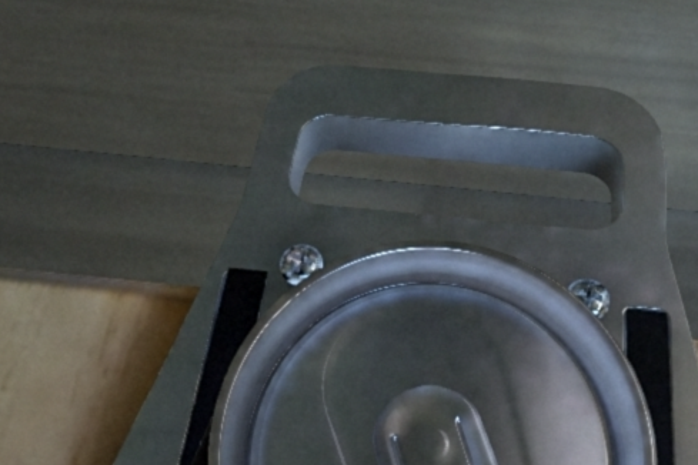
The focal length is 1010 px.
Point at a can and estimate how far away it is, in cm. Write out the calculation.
Pixel: (416, 361)
Endpoints: (209, 437), (653, 437)
Size in the image = 653 - 209 = 444 px
Real size: about 5.1 cm
Distance from the camera = focal length * real size / size in the image = 1010 * 5.1 / 444 = 11.6 cm
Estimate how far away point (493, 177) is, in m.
1.186
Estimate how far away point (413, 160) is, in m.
1.202
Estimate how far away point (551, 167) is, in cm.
32.7
